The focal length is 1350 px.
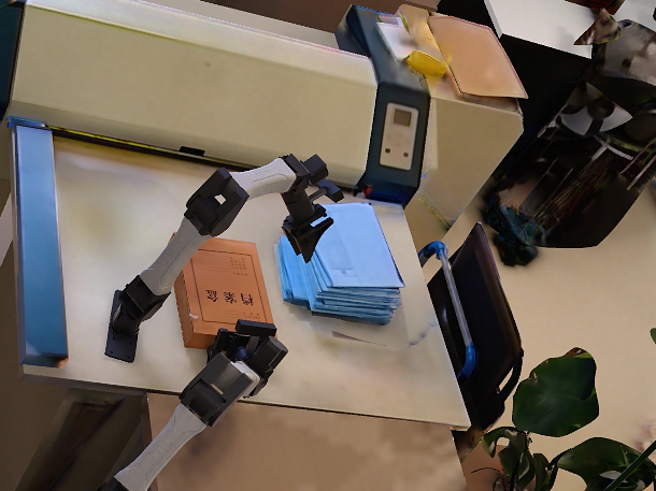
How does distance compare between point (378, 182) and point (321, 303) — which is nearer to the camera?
point (321, 303)

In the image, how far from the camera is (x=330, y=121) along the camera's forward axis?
12.314ft

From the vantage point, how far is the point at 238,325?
3.025 metres

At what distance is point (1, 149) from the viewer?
11.530ft

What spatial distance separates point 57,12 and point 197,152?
0.518 m

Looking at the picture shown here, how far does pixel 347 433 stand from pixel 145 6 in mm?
1268

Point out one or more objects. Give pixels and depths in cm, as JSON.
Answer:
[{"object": "blue folder", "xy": [296, 292], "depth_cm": 339.0}, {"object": "green potted plant", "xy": [551, 392], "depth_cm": 311.7}]

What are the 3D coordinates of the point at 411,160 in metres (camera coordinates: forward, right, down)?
(3.851, 0.238, -0.242)

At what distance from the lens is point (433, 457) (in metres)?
3.270

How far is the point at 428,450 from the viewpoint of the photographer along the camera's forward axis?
3.276 metres

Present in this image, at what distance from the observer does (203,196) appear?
2.915m

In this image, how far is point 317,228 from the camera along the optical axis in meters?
3.169

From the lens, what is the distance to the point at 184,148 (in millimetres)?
3596

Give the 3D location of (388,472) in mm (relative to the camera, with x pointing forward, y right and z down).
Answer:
(3175, 143, 534)

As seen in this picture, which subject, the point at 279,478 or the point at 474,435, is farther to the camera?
the point at 474,435

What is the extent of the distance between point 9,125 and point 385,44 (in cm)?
117.4

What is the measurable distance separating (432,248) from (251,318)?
2.542 feet

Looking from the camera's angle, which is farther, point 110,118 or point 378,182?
point 378,182
